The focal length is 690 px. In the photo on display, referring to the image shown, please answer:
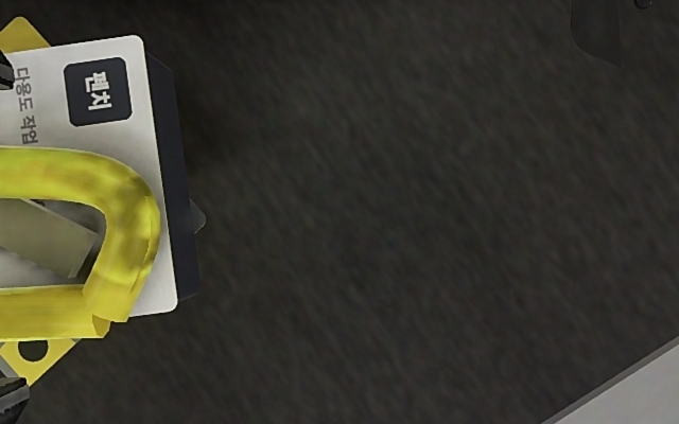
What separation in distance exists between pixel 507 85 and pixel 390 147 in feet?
0.155

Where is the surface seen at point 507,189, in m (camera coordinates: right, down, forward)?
(0.060, -0.008, 0.246)

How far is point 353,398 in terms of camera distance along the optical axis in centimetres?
24.7

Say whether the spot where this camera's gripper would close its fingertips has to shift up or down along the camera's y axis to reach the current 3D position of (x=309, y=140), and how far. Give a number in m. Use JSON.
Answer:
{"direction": "up", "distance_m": 0.031}

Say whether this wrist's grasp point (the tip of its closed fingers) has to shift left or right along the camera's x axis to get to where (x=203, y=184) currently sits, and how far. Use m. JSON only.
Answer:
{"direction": "right", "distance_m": 0.034}

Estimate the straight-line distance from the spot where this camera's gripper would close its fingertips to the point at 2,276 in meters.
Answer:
0.021

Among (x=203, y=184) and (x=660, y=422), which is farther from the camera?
(x=660, y=422)

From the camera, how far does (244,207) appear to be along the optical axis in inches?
9.84

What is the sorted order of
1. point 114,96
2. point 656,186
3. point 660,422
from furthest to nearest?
point 660,422, point 656,186, point 114,96

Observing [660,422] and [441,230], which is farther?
[660,422]

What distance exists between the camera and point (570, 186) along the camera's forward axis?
245 millimetres

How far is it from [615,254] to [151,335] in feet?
0.553

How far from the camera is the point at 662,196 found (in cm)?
24.4

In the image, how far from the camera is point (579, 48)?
24.6 cm

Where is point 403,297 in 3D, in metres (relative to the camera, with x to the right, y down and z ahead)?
(0.023, 0.031, 0.247)

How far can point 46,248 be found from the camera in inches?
6.67

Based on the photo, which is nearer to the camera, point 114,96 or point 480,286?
point 114,96

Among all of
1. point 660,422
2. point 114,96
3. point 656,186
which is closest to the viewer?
point 114,96

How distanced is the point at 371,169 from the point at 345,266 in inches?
1.43

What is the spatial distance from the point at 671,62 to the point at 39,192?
0.211 metres

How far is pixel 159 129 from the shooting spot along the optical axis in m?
0.183

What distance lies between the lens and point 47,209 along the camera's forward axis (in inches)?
6.84

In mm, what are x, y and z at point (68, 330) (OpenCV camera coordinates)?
(-64, 28, 163)

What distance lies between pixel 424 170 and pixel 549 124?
0.047m

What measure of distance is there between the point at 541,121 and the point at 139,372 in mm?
170

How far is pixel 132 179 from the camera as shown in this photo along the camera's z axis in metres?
0.164

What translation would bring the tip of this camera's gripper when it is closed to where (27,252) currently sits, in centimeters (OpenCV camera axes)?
(0.7, 0.5, 1.2)
